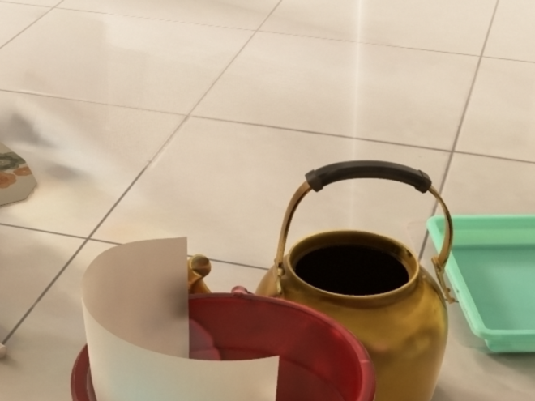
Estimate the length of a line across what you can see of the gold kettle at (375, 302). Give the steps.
Physical size ≈ 18.6 cm
Edges: (261, 279), (448, 317)
Size in pixels = sqrt((448 - 261)^2 + (317 - 279)^2) = 191 px
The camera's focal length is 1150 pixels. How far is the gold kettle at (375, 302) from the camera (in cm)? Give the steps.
Depth = focal length * physical size / size in pixels = 1150 * 18.6 / 191 = 112.0 cm
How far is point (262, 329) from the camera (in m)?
1.034
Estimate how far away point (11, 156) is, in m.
1.680
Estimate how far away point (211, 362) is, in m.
0.802
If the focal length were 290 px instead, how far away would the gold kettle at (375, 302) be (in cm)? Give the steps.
Depth = focal length * physical size / size in pixels = 290 * 18.6 / 191 = 28.2 cm
